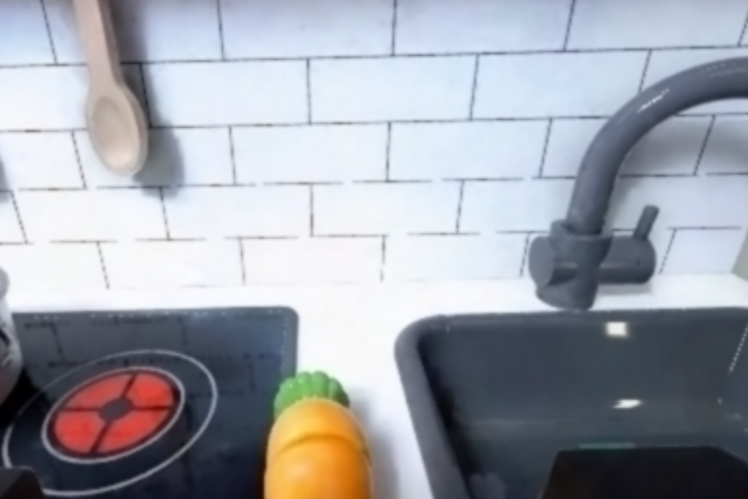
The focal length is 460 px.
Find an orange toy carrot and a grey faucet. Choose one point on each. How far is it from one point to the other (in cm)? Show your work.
Orange toy carrot: at (327, 494), depth ≈ 13.4 cm
Grey faucet: at (574, 257), depth ≈ 27.2 cm
Gap in the image plane ≈ 16.7 cm
Depth gap = 27.2 − 13.4 = 13.8 cm
Straight-line distance = √(gap in the image plane² + depth gap²) = √(16.7² + 13.8²) = 21.7 cm
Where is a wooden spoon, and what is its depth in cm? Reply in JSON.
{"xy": [105, 113], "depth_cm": 26.1}
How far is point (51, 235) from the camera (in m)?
0.313
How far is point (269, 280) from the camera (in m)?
0.327
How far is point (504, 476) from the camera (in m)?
0.249
